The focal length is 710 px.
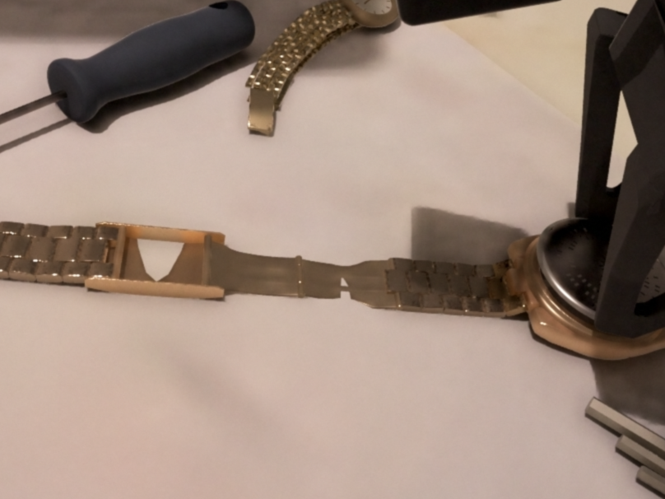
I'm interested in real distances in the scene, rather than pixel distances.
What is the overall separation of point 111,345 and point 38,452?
0.126ft

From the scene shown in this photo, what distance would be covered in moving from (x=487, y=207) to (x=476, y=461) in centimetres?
11.8

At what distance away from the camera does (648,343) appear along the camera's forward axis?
10.02 inches

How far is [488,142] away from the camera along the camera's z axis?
33.1 cm

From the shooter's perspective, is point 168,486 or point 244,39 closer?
point 168,486

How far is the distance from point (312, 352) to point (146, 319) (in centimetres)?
5.4

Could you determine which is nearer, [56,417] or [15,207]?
[56,417]

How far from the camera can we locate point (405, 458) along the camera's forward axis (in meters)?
0.21

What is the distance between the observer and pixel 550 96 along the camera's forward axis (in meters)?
0.38

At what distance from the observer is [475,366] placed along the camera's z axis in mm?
242

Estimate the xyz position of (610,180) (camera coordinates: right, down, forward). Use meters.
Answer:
(0.129, -0.032, 0.333)

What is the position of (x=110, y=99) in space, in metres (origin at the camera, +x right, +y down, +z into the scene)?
(-0.088, -0.060, 0.279)

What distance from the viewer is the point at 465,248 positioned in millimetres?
280

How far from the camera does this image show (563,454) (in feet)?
0.74

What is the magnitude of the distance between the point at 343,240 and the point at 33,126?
0.418 ft

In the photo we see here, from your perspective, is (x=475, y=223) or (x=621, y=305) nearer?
(x=621, y=305)

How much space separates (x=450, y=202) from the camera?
297 millimetres
